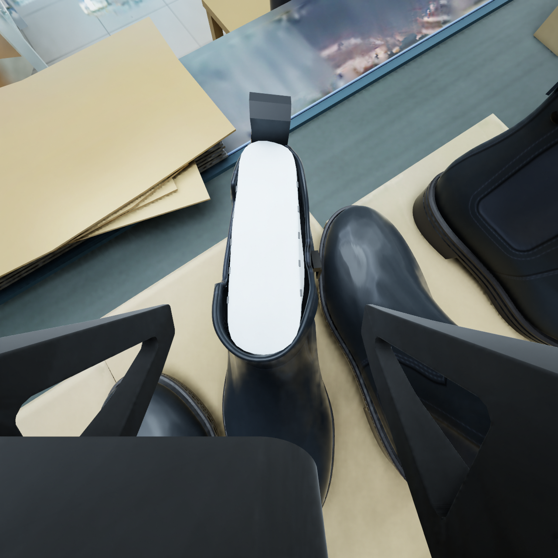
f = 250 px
Tell me if the black leather boot at (269, 206) is beyond 2 inches from the camera. Yes or no?
yes
Say the depth of the flat cardboard sheets at (94, 169). Use inches. A rough figure will do.
~13 inches
How much distance separates the camera from the spot at pixel (346, 261)? Use inches. A rough figure will do.
~9 inches
